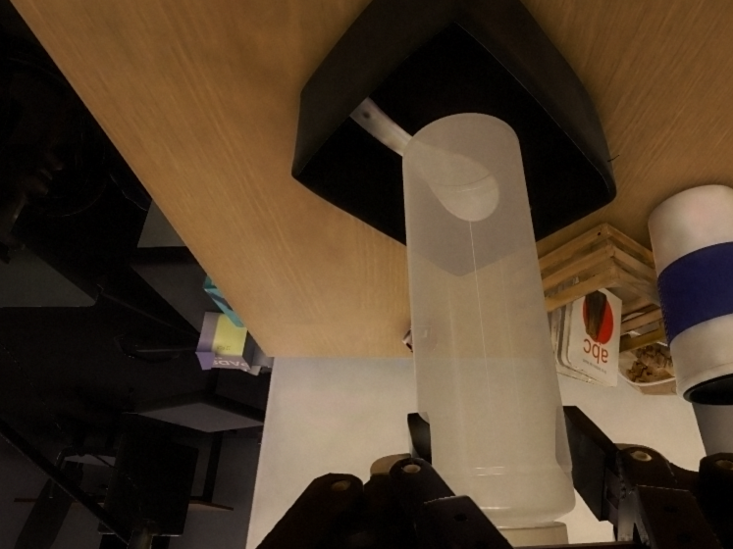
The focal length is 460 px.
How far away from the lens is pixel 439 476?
0.108 meters

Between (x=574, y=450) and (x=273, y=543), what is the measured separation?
3.86 inches

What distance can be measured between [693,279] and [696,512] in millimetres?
310

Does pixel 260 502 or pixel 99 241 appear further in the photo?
pixel 99 241

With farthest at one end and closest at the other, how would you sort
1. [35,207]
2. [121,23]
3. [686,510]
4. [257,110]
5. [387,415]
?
1. [387,415]
2. [35,207]
3. [257,110]
4. [121,23]
5. [686,510]

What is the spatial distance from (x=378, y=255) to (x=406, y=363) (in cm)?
36.8

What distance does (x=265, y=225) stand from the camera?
1.453ft

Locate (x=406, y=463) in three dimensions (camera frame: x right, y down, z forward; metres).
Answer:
(0.011, 0.051, 0.116)

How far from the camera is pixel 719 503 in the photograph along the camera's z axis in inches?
3.88

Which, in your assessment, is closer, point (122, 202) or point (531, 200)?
point (531, 200)

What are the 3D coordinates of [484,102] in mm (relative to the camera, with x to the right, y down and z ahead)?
(77, -106, 306)

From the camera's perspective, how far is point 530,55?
244 millimetres

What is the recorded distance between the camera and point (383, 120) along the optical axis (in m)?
0.310

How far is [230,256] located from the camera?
489 mm

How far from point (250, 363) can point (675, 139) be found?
0.861 meters

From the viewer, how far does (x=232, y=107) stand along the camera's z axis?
0.336 m

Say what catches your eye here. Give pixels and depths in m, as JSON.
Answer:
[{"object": "abc book", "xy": [598, 324], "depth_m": 0.463}, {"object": "white travel cup", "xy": [725, 276], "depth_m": 0.314}, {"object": "translucent bottle", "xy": [478, 251], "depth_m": 0.159}]

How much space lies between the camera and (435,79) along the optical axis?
297 millimetres
